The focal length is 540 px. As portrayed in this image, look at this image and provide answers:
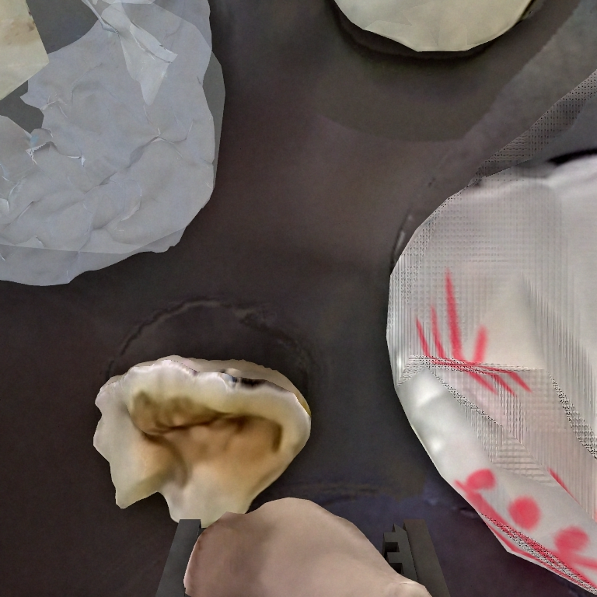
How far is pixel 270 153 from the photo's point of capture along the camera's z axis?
20.7 centimetres

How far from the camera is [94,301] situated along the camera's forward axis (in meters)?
0.197

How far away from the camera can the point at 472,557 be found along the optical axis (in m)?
0.164

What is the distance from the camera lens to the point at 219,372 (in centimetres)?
16.0

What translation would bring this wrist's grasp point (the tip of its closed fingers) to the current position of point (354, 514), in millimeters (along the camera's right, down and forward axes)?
(17, 25, 77)

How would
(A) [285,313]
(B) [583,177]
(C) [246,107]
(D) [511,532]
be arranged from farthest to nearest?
(C) [246,107]
(A) [285,313]
(D) [511,532]
(B) [583,177]

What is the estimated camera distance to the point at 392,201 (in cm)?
19.7

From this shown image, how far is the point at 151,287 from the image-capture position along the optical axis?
197mm

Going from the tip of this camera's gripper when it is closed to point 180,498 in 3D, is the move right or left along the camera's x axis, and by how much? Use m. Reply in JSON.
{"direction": "left", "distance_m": 0.036}

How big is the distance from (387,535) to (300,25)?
0.202m

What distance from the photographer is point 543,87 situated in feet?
0.668

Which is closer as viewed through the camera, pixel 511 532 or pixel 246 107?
pixel 511 532

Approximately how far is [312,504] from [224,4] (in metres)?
0.213

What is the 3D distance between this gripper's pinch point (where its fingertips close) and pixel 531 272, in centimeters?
7.0

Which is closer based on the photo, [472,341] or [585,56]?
[472,341]

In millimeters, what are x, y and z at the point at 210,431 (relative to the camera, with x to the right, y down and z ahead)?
(-27, 40, 162)

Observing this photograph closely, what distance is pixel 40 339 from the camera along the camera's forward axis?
0.640 feet

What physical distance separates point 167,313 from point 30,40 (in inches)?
4.64

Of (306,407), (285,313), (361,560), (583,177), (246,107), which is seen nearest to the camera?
(361,560)

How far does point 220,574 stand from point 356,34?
20.5 centimetres

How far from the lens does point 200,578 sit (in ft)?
0.262

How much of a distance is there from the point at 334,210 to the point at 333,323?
0.141 feet

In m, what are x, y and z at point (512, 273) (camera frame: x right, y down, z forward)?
(0.046, -0.005, 0.114)

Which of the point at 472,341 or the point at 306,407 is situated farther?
the point at 306,407

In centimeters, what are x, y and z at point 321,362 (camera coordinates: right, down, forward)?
(0.8, 2.2, 18.4)

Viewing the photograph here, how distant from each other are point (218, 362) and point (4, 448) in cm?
8.1

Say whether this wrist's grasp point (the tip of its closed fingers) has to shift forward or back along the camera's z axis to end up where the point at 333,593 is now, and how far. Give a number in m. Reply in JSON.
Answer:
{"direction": "back", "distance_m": 0.017}
